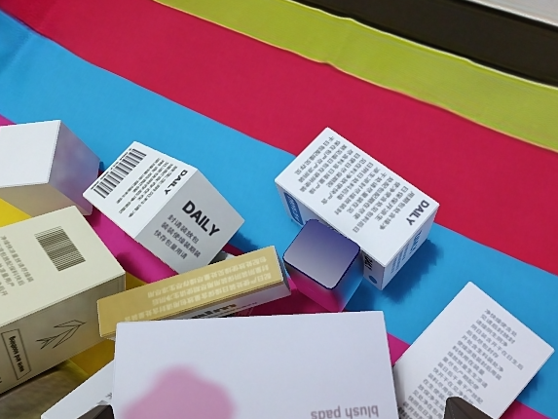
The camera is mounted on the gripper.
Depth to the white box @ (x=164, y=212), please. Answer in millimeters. Looks like 190 mm.
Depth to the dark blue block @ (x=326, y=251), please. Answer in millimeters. Looks like 183 mm.
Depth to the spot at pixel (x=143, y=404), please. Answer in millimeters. Looks like 124 mm.
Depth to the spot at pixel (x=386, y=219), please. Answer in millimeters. Looks like 194 mm.
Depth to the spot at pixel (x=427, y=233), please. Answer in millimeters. Looks like 218 mm.
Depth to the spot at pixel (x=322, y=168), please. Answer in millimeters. Looks like 211 mm.
